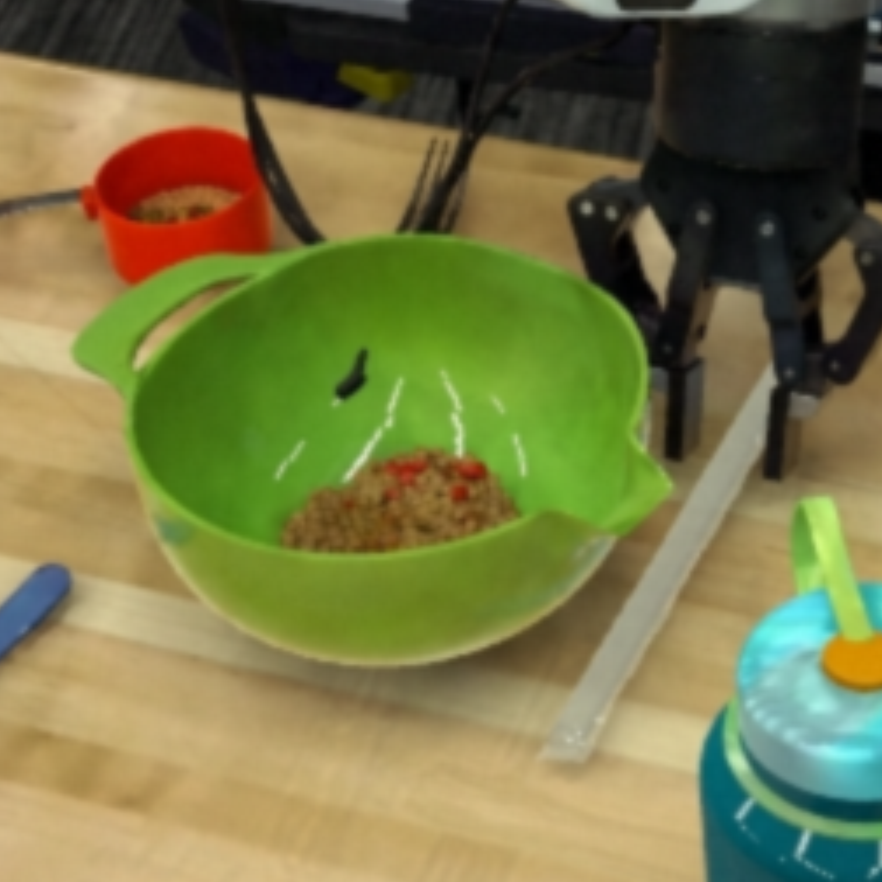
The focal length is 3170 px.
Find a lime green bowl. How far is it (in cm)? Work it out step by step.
Location: (519, 365)
Endpoints: (140, 494), (650, 390)
Apparent size = sqrt((650 - 140)^2 + (494 - 390)^2) = 520 px
Actual size ≈ 19.1 cm
Distance = focal length * actual size / apparent size = 3170 * 19.1 / 520 = 116.4 cm
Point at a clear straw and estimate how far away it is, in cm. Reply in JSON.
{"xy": [719, 477], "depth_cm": 120.3}
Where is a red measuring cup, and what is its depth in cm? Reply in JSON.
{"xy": [124, 173], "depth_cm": 136.1}
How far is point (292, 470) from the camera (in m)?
1.215
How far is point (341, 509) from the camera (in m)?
1.205
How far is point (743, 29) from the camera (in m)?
1.117
